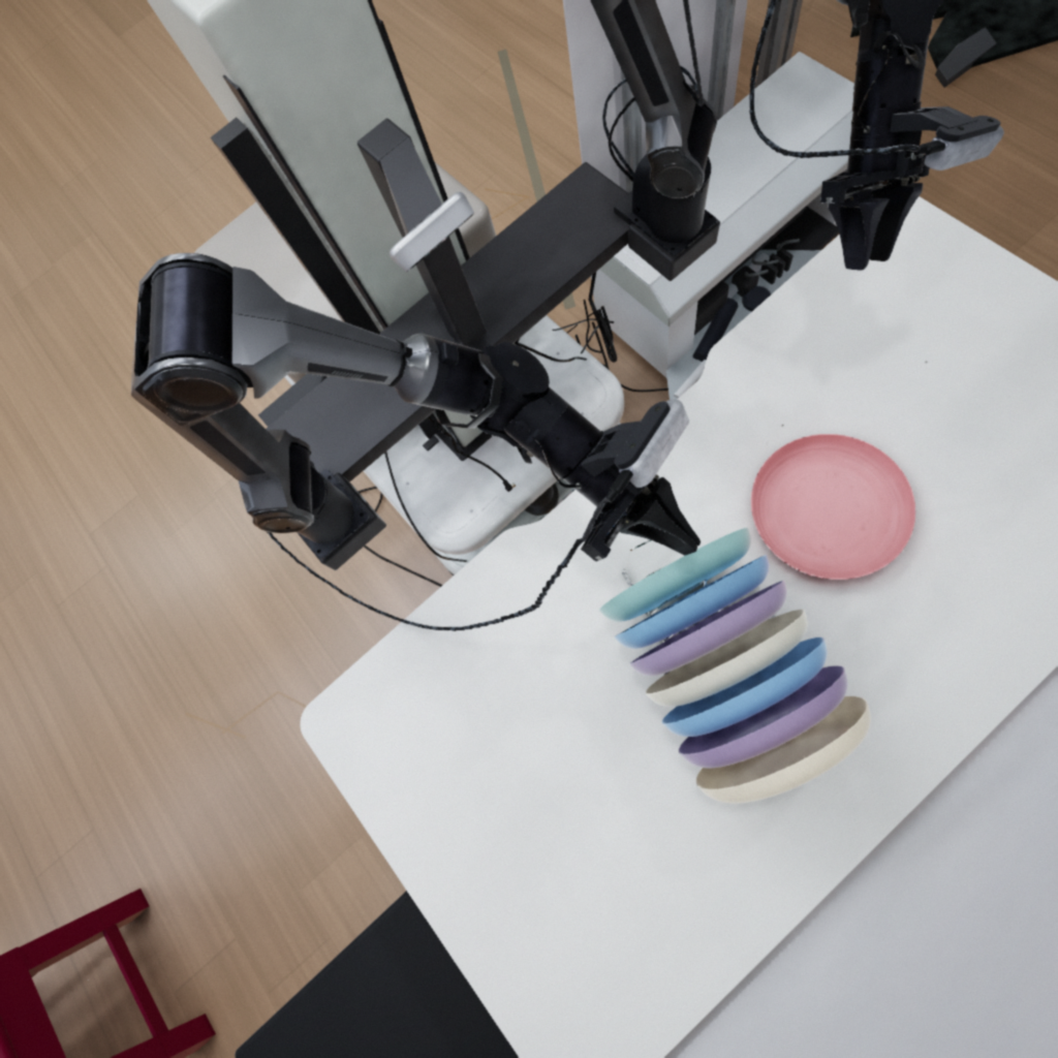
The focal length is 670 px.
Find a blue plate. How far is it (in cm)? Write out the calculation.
Pixel: (661, 625)
Edges: (624, 645), (768, 568)
Apparent span = √((768 - 624)² + (645 - 568)²) = 163 px
Real span ≈ 17.9 cm
Distance from the camera = focal length · real span / apparent span = 670 · 17.9 / 163 = 73.6 cm
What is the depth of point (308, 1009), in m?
0.96
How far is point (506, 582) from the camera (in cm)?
93.9
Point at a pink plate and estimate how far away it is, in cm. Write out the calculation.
Pixel: (797, 498)
Edges: (833, 433), (833, 579)
Apparent span = 579 - 433 = 146 px
Real span ≈ 19.8 cm
Distance from the camera = focal length · real span / apparent span = 670 · 19.8 / 146 = 90.9 cm
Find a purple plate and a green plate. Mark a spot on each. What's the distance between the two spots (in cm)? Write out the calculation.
Purple plate: at (714, 629), depth ≈ 67.9 cm
Green plate: at (699, 562), depth ≈ 70.5 cm
Gap across the image ≈ 6.7 cm
Depth gap = 70.5 - 67.9 = 2.6 cm
Straight-line distance = √(gap across the image² + depth gap²) = √(6.7² + 2.6²) = 7.2 cm
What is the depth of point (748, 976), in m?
0.78
